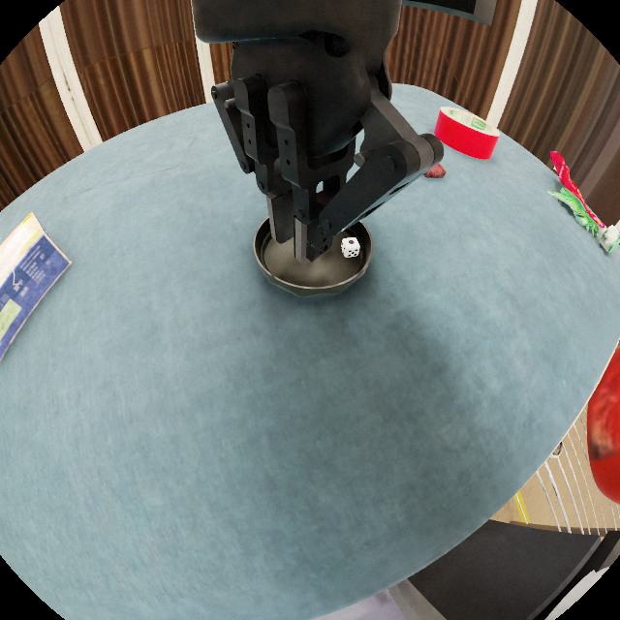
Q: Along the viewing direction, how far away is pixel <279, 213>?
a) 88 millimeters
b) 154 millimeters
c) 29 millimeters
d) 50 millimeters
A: b)
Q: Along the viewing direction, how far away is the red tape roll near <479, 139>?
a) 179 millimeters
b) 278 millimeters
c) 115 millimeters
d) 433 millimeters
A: b)
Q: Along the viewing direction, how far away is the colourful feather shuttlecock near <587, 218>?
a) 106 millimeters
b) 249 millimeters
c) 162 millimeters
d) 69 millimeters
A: b)
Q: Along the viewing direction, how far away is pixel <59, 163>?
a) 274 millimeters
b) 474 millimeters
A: b)
